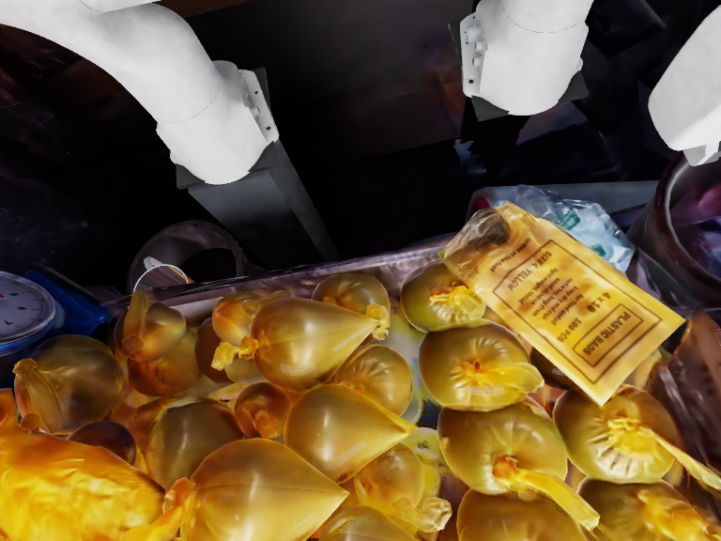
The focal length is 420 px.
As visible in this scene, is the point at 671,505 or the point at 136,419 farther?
the point at 136,419

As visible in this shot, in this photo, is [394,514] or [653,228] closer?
[394,514]

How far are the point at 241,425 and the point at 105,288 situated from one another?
82.4cm

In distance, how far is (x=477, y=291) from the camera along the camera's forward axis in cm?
56.1

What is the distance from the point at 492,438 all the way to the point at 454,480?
0.137 m

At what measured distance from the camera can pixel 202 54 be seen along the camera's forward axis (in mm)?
535

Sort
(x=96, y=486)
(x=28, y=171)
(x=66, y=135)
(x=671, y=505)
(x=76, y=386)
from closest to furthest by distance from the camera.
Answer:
(x=96, y=486), (x=671, y=505), (x=76, y=386), (x=66, y=135), (x=28, y=171)

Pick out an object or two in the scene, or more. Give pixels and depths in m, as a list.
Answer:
- golden-yellow bulb (280, 342): 0.506 m
- yellow printed packet (503, 260): 0.542 m

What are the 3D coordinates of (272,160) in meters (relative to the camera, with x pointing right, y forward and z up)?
(-0.143, 0.691, 0.180)

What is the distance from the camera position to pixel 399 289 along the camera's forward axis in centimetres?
70.4

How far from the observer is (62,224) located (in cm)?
170.2

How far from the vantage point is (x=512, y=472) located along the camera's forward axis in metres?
0.486

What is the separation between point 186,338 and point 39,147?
1.277 m

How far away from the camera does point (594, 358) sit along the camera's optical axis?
0.507 metres

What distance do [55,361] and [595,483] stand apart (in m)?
0.675

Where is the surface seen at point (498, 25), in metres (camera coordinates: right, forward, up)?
(0.190, 0.587, 0.338)

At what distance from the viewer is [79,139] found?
4.461ft

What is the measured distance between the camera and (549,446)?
0.513 meters
